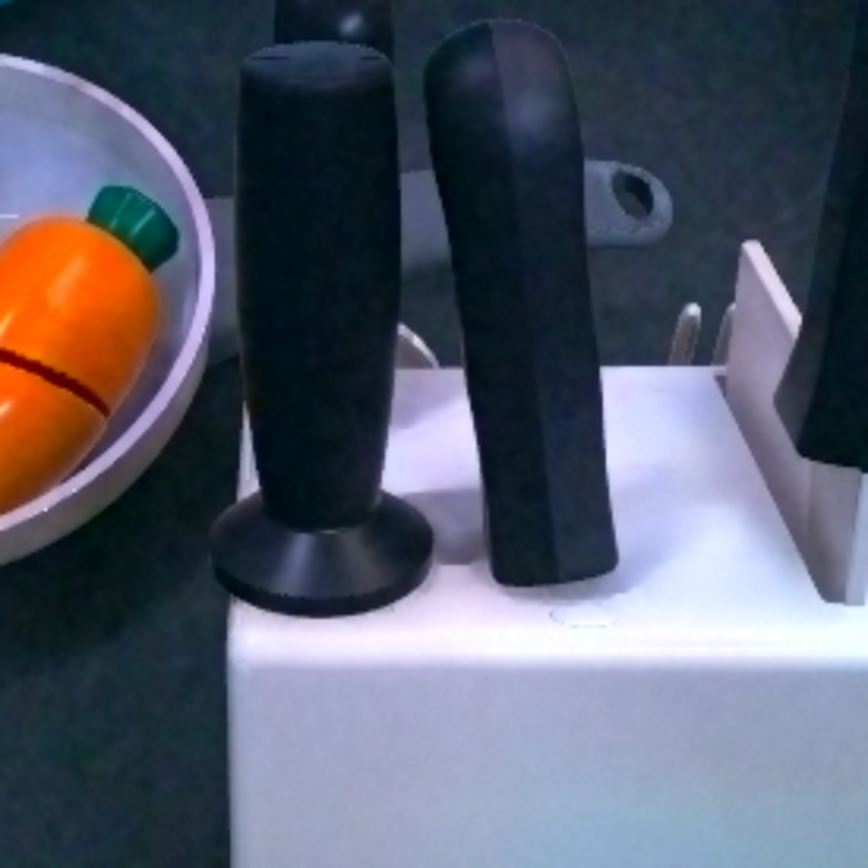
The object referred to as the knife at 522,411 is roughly 55mm long.
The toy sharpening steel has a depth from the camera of 168mm.
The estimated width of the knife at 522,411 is 12mm.
